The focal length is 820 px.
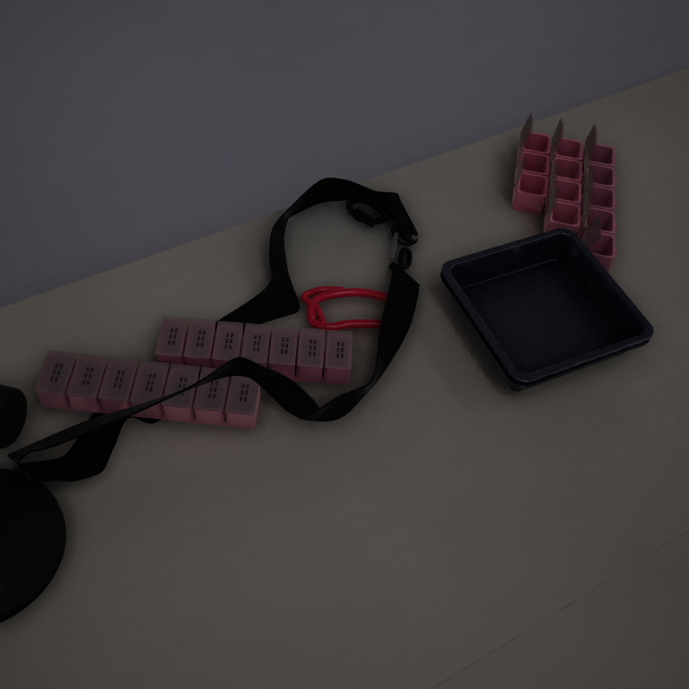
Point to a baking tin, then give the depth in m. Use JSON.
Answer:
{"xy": [579, 302], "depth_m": 0.615}

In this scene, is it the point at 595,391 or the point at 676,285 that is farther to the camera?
the point at 676,285

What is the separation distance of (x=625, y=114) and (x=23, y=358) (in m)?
0.57

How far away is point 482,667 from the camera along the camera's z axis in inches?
17.93

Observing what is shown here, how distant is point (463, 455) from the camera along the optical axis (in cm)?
53.6

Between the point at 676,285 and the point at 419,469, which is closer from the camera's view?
the point at 419,469

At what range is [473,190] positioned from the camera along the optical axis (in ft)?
2.27

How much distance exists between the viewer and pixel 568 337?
0.59 metres

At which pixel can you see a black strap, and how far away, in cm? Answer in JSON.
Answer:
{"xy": [91, 436], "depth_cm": 52.4}

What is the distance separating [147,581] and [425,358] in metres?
0.24

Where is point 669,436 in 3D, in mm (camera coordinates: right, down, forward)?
(219, 62, 556)

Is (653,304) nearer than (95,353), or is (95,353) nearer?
(95,353)

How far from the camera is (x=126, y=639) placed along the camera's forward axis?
1.482ft

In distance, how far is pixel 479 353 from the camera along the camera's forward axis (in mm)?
588

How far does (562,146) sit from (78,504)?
49.3 centimetres

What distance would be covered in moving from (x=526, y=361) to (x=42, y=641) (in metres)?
0.35

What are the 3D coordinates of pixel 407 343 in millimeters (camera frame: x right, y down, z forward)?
(45, -1, 589)

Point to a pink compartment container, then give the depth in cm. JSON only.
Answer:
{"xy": [583, 180], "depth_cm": 68.8}

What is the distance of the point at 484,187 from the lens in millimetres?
695

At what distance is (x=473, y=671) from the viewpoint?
17.86 inches
